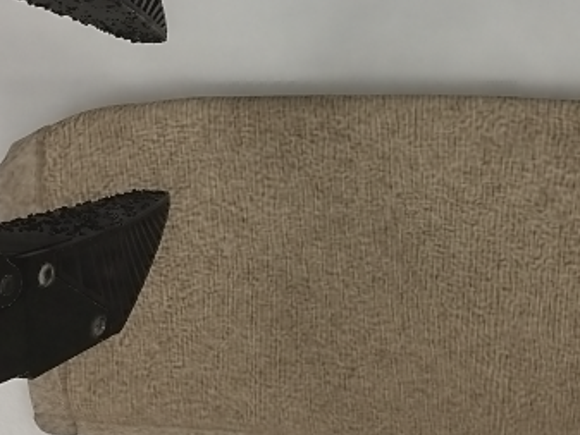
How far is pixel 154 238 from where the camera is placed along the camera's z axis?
185 millimetres

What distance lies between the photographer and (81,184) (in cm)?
24.8

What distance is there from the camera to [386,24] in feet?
0.75

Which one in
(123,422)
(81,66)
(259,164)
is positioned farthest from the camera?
(123,422)

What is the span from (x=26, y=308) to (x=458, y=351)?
16.5cm

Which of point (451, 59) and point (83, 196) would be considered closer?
point (451, 59)

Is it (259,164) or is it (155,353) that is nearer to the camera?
(259,164)

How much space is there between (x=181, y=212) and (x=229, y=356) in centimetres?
6.4

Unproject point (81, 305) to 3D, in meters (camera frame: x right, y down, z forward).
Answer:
(-0.046, 0.019, 0.149)

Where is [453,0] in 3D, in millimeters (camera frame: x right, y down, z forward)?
(59, -79, 219)

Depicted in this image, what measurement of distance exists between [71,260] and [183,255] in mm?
114

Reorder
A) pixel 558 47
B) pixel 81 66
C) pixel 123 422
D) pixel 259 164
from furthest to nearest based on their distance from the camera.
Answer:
pixel 123 422 > pixel 81 66 > pixel 259 164 > pixel 558 47

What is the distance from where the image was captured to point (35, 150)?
9.75 inches

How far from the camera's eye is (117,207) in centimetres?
18.0

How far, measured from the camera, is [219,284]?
0.858ft

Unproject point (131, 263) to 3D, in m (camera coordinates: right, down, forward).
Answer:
(-0.040, 0.012, 0.171)

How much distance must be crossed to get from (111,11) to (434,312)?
155 millimetres

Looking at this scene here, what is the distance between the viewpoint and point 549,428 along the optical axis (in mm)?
240

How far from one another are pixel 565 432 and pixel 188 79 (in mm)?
205

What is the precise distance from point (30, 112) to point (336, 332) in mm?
155

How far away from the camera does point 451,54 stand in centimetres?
22.4

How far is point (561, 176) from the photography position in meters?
0.21

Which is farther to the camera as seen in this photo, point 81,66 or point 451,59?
point 81,66
